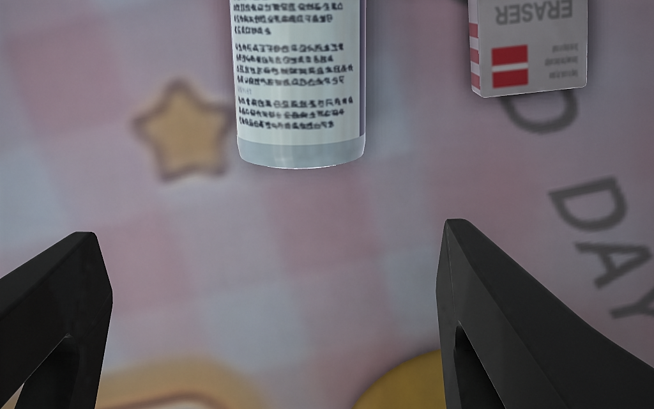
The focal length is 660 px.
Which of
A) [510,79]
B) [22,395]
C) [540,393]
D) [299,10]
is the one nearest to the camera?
[540,393]

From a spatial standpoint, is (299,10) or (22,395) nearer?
(22,395)

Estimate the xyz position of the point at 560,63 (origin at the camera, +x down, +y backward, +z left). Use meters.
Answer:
(-0.033, -0.153, -0.054)

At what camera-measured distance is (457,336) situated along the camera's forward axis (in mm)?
85

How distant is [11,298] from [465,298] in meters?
0.051

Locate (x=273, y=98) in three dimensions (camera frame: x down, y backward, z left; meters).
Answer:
(-0.022, -0.138, 0.011)

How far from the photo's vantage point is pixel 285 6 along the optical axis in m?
0.131

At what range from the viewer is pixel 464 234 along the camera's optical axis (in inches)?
3.31

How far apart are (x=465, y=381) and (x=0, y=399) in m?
0.053

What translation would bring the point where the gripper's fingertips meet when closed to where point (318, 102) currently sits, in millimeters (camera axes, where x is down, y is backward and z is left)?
(-29, -41, -7)

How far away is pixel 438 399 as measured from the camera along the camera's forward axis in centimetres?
16.6

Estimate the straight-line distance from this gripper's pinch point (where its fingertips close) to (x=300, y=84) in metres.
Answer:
0.051

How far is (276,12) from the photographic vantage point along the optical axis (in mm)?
132

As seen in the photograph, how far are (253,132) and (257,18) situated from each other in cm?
2.4

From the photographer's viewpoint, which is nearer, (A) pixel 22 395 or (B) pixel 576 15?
(A) pixel 22 395

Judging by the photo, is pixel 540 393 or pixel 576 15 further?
pixel 576 15

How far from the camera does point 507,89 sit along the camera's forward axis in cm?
15.5

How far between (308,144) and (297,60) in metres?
0.018

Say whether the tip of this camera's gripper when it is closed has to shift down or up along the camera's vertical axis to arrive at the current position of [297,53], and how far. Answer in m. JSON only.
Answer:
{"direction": "up", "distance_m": 0.039}

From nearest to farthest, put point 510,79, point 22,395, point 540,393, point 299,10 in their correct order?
point 540,393
point 22,395
point 299,10
point 510,79

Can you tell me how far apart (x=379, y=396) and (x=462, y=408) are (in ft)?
0.344

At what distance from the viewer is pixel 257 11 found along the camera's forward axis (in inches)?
5.26

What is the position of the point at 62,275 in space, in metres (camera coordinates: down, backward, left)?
(0.009, -0.082, 0.033)

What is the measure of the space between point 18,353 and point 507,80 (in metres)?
0.121

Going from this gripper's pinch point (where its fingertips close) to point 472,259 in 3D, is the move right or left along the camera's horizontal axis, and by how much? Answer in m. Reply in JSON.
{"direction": "right", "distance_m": 0.025}

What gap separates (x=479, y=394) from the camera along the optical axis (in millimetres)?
82

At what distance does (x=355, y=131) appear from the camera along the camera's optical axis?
0.145 metres
